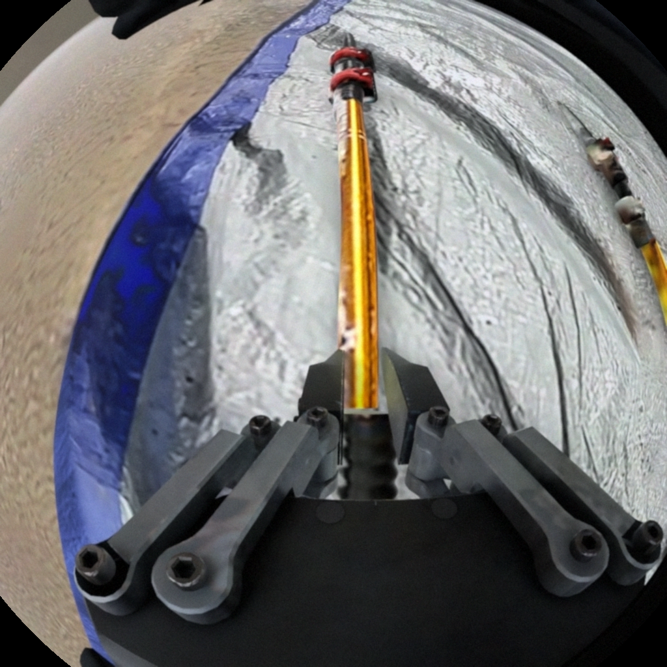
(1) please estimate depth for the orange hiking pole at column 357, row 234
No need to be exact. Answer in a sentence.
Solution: The distance between the lens and the orange hiking pole at column 357, row 234 is 13 cm.
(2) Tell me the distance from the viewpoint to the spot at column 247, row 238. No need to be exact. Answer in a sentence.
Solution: The z-distance from the camera to the spot at column 247, row 238 is 16 cm.
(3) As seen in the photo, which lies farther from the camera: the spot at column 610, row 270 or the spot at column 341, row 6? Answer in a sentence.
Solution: Checking the spot at column 610, row 270 against the spot at column 341, row 6, the farther from the camera turns out to be the spot at column 341, row 6.
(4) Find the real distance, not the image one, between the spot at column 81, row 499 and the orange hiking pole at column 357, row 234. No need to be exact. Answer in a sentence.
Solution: Between the spot at column 81, row 499 and the orange hiking pole at column 357, row 234, the distance is 25 cm.
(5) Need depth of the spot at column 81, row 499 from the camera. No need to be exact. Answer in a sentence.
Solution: In camera coordinates, the spot at column 81, row 499 has a depth of 13 cm.
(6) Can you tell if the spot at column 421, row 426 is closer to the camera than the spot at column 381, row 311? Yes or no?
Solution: Yes.
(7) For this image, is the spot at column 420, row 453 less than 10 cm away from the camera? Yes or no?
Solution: Yes.
